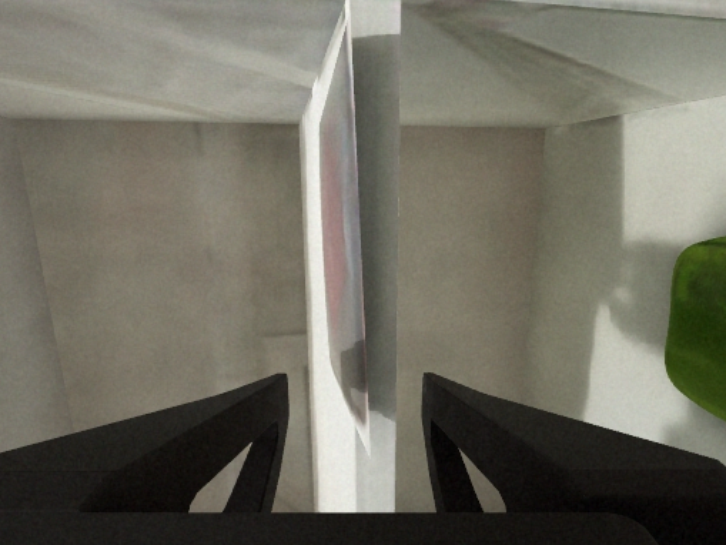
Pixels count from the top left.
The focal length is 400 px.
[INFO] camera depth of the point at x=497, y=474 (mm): 58
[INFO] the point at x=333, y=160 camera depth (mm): 121
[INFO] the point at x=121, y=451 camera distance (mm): 46
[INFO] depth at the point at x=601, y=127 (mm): 347
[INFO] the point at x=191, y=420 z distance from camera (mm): 61
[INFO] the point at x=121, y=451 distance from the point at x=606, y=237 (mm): 387
